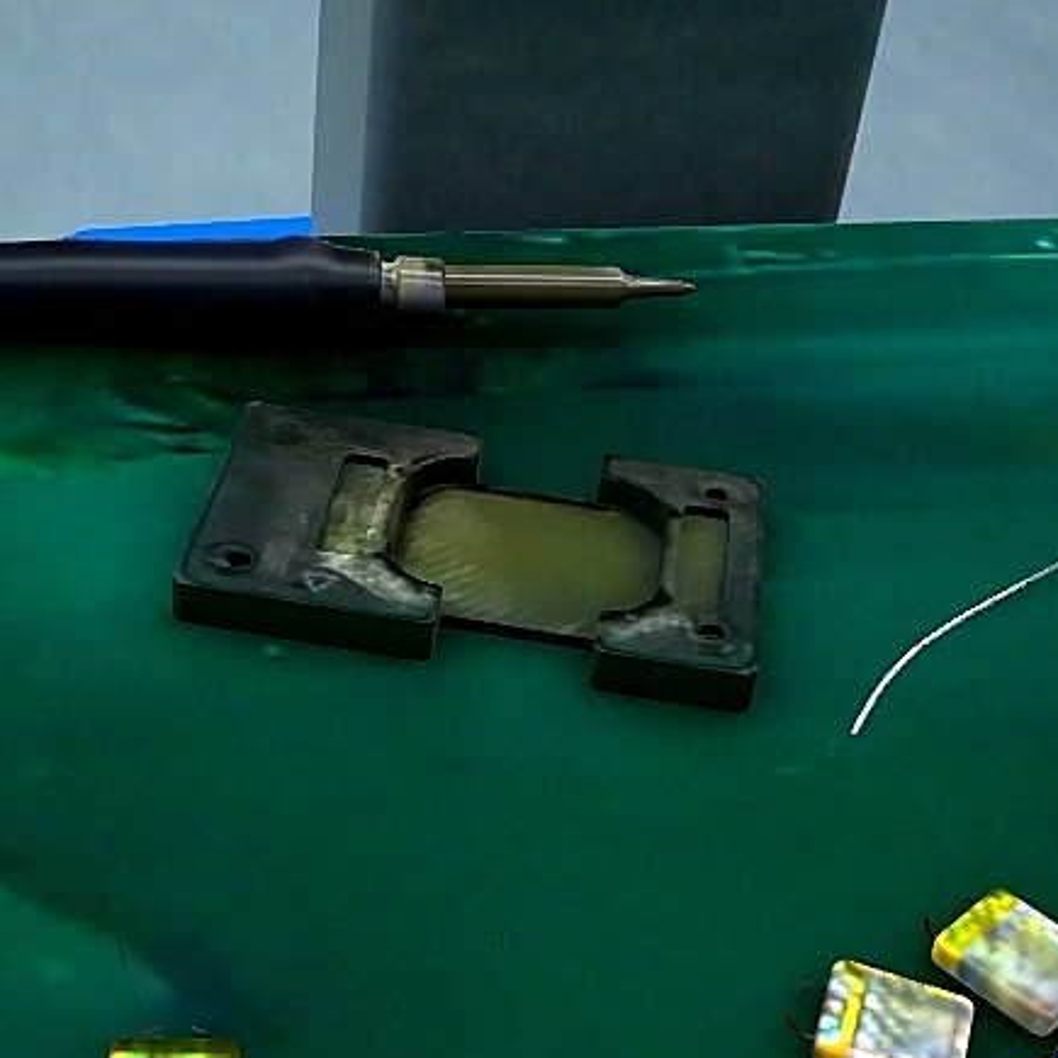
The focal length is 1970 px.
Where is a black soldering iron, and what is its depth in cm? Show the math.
Position in the image: (57, 283)
Opposite edges: (147, 240), (147, 330)
Apparent size = 330 - 240 = 90 px
Physical size ≈ 1.7 cm
Distance from the camera = focal length × physical size / apparent size = 1970 × 1.7 / 90 = 37.2 cm
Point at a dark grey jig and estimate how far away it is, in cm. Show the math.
Position in the image: (672, 631)
Opposite edges: (204, 505), (760, 597)
Apparent size = √((760 - 204)² + (597 - 505)²) = 564 px
Physical size ≈ 9.3 cm
Distance from the camera = focal length × physical size / apparent size = 1970 × 9.3 / 564 = 32.5 cm
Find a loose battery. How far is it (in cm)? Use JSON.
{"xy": [1005, 954], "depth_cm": 26.5}
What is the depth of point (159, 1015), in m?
0.256
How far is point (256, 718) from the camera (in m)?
0.302
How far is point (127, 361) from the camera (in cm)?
38.0
